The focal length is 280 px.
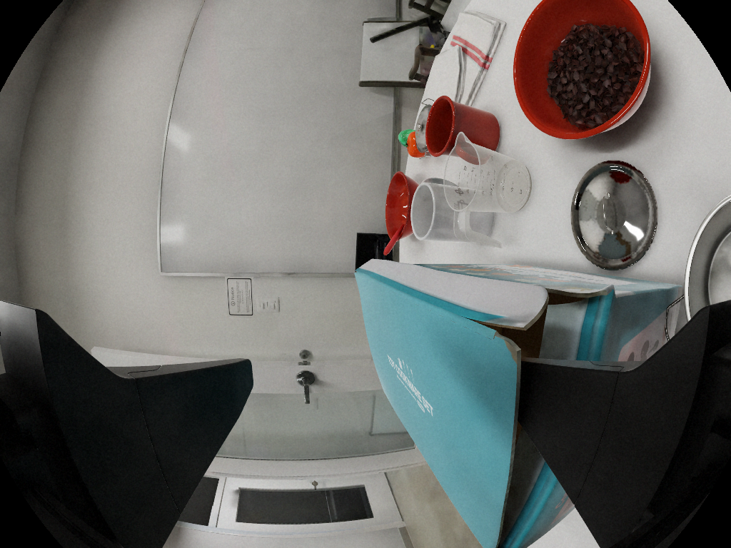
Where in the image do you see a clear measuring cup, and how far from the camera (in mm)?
(468,172), 331 mm

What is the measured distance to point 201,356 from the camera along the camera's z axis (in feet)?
4.382

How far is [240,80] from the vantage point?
1129 mm

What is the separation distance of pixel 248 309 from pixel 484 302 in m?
1.427

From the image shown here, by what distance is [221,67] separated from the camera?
1.086 metres

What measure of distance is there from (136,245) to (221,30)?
4.310 ft

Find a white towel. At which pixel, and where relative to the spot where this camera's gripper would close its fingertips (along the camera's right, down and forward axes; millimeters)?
[463,53], offset (167, -420, 274)

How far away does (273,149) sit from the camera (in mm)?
1241

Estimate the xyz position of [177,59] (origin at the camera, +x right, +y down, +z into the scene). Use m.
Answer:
(-1.074, -1.224, 1.013)

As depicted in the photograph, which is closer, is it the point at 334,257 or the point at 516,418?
the point at 516,418

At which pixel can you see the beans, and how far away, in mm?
[587,78], 154 mm

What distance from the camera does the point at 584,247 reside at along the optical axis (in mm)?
212

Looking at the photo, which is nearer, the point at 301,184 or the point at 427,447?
the point at 427,447

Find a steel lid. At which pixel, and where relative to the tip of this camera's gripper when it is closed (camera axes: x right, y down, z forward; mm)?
(607, 193), offset (212, -107, 90)

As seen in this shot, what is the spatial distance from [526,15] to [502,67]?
9.3 cm

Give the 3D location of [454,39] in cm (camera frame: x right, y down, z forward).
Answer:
(16.6, -43.8, 37.9)

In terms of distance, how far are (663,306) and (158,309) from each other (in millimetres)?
1744

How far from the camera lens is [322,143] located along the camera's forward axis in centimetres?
128.6

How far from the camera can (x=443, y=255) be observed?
0.516 m

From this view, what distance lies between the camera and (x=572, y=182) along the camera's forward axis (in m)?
0.222

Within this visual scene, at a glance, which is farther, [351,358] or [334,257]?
[351,358]
